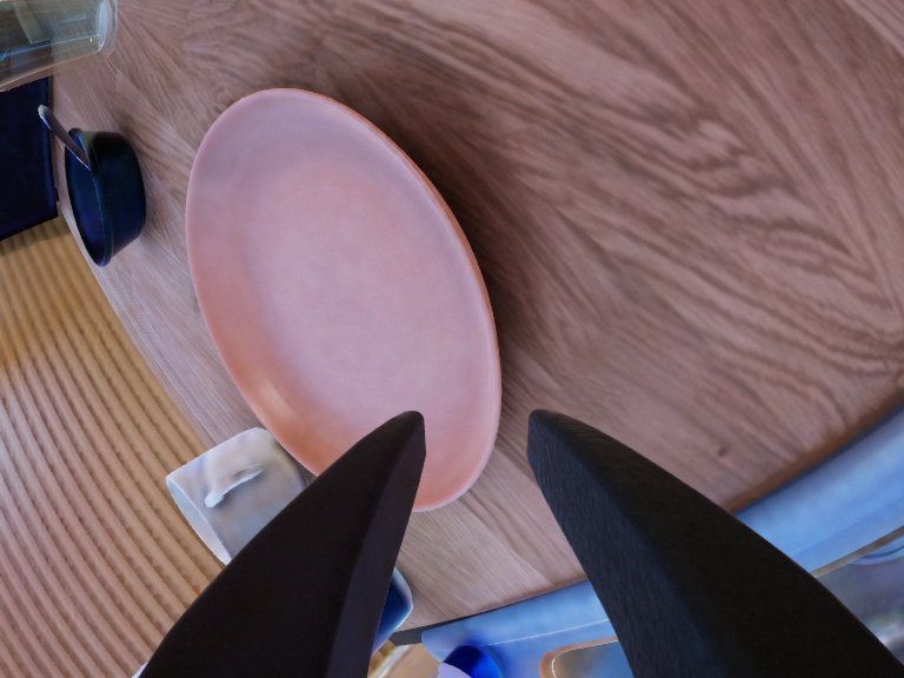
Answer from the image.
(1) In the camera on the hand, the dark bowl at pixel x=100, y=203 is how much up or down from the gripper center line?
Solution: 74 mm up
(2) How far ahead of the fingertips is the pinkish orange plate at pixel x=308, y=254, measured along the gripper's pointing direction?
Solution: 116 mm
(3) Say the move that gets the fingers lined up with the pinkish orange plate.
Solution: 71 mm to the left; 31 mm up
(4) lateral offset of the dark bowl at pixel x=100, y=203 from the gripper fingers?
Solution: 258 mm to the left
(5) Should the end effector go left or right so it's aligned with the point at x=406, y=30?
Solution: left
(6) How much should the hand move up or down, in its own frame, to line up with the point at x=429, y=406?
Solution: 34 mm down
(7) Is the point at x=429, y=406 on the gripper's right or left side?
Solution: left
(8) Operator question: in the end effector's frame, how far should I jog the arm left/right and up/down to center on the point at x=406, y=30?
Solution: 21 mm to the left; 114 mm up
